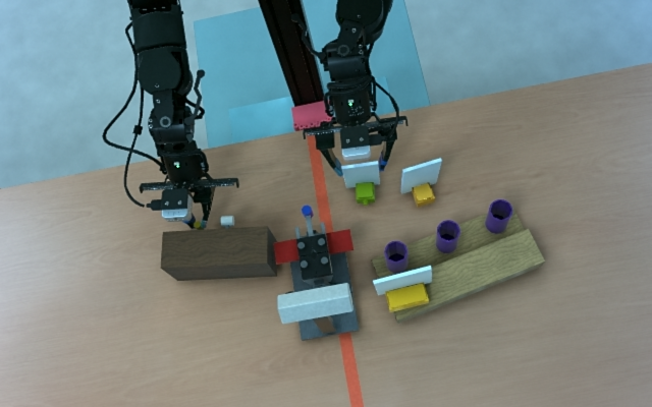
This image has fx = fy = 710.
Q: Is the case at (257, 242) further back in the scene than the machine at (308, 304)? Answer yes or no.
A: Yes
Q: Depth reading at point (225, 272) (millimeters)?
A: 1176
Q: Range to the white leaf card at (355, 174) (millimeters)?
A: 1188
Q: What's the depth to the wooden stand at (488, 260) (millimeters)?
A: 1144
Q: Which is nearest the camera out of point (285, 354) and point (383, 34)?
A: point (285, 354)
